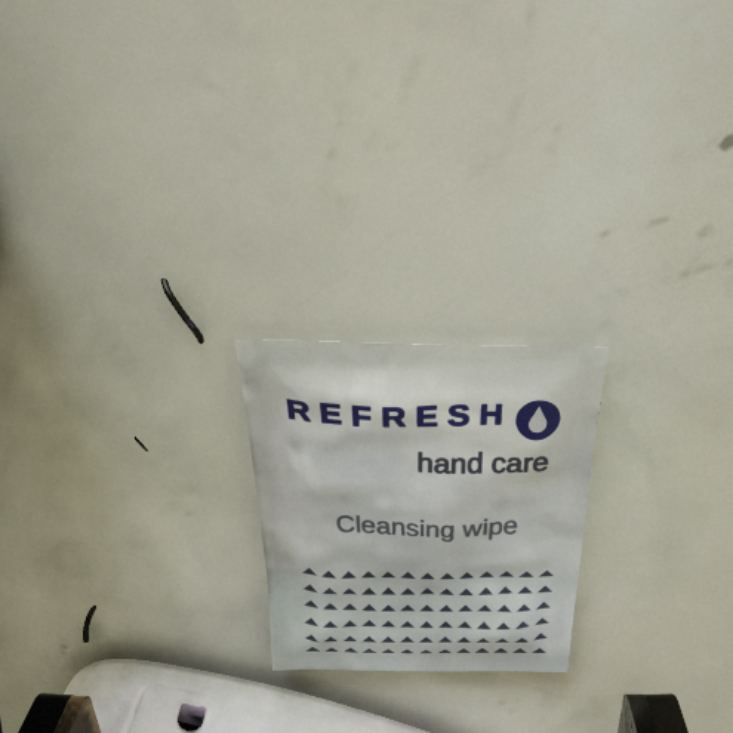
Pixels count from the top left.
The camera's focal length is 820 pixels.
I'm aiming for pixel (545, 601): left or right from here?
Right.
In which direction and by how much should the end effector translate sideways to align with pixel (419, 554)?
Right by 0.3 inches.
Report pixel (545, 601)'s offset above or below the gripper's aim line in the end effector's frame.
Down by 0.7 inches.
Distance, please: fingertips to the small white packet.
1.4 inches.
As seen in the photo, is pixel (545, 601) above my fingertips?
Yes.
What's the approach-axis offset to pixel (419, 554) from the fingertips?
1.4 inches.
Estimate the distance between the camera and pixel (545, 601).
6.8 inches.
